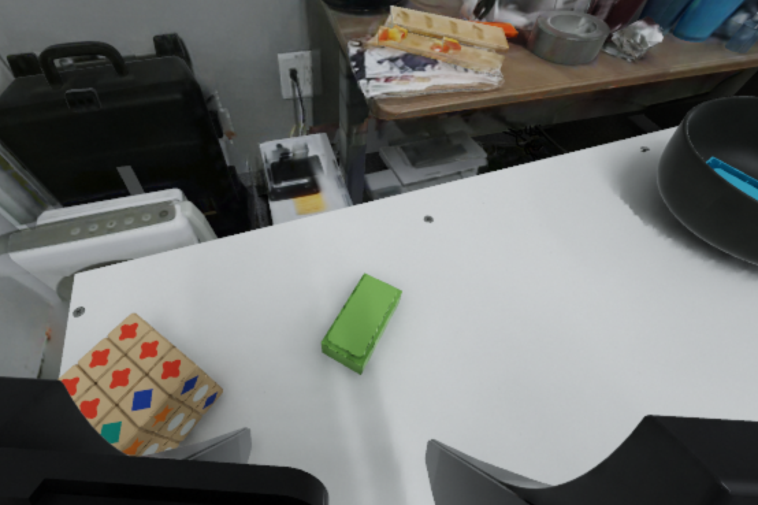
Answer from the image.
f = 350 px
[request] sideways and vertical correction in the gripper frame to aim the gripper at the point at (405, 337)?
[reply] right 4.6 centimetres / down 2.4 centimetres
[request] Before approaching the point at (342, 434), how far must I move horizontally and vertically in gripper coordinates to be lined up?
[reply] right 0.2 centimetres / down 5.9 centimetres
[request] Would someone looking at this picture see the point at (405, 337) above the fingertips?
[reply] yep
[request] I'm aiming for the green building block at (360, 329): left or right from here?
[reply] right
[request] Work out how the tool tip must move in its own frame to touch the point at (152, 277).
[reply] left 15.8 centimetres / up 0.0 centimetres / forward 14.5 centimetres
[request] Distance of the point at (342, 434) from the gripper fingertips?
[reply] 7.9 centimetres
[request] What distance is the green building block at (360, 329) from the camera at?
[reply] 23.2 centimetres
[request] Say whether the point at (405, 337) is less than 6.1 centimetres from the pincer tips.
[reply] nope
